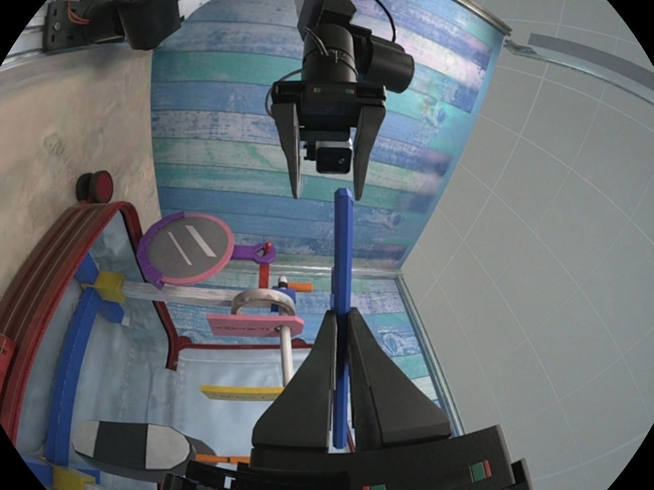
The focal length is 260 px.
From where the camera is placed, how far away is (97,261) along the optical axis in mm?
317

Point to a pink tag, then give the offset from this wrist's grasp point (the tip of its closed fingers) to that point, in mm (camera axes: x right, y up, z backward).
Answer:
(255,327), offset (-103, -74, -196)

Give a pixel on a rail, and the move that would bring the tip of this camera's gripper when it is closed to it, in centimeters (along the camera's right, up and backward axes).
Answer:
(289, 373), offset (-5.3, -12.2, -15.9)

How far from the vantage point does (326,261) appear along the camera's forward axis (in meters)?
1.002

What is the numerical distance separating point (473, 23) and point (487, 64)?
0.452 ft

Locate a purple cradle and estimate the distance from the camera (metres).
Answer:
(154,275), 0.254 metres

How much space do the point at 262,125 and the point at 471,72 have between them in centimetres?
64.0

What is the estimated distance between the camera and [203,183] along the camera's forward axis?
0.692 metres

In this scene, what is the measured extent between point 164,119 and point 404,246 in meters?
0.955

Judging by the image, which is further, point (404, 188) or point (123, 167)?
point (404, 188)

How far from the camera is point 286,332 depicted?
329 mm

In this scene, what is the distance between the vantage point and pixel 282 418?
0.058m

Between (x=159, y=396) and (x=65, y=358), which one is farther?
(x=159, y=396)

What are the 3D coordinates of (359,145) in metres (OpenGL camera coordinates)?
(0.027, 0.080, -0.196)

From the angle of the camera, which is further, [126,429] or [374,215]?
[374,215]

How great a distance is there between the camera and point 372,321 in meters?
0.911

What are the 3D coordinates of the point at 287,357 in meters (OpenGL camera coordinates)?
(-0.050, -0.143, -0.303)

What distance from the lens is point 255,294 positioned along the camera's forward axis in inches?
12.43

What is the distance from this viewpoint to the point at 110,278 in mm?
290

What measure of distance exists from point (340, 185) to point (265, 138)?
10.58 inches
